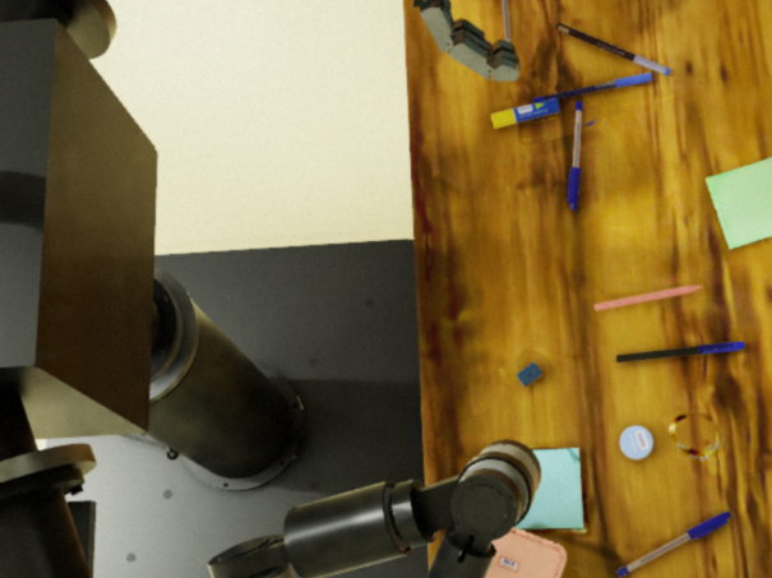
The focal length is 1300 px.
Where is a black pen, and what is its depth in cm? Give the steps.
Pixel: (726, 345)
Edges: (616, 358), (745, 345)
Size in pixels = √((745 - 616)² + (358 - 345)²) = 130 px
Real size ≈ 15.2 cm
Depth = focal length · real size / size in pixels = 1300 · 15.2 / 130 = 152.0 cm
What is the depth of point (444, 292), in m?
1.583
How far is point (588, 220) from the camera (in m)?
1.604
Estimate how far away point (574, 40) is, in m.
1.682
